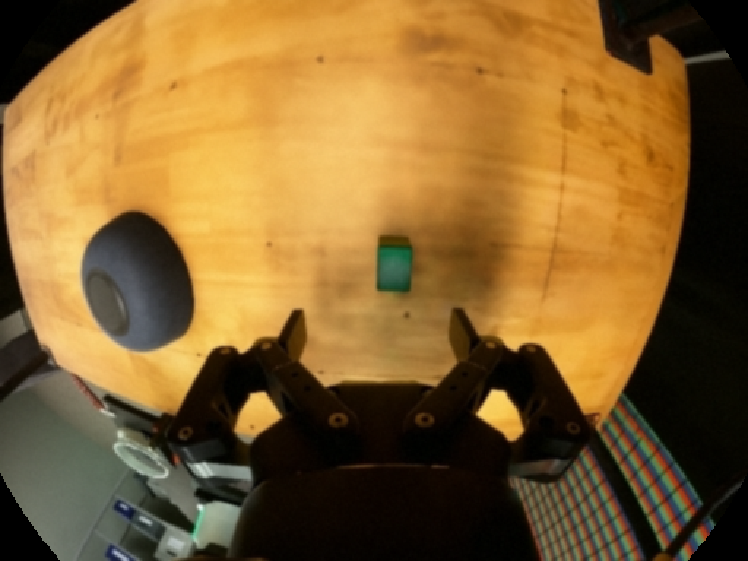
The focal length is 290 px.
> If I wanted my jaws lined up with the bowl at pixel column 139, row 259, how far would I slide sideways?
The lateral offset of the bowl from the gripper fingertips is 224 millimeters left.
> In the camera's picture, would you move the gripper up or down to point at pixel column 322, row 238?
Aiming the end effector at pixel column 322, row 238 requires, in the camera image, a move up.
> How far the fingers are from the green block?
The distance separating the green block from the fingertips is 48 millimeters.
> I want to point straight at the bowl. In my camera view, up or down?
In the wrist camera frame, the gripper points at the bowl by going up.
> Break down the path from the hand to pixel column 75, row 218 into its three gripper-frame parts.
To bring the fingertips to pixel column 75, row 218, the gripper must move 418 millimeters left, 76 millimeters up and 99 millimeters forward.
> How much farther forward along the gripper's pointing direction is pixel column 558, row 298 than the fingertips?
Along the tool axis, pixel column 558, row 298 sits beyond the tool tip by 79 millimeters.
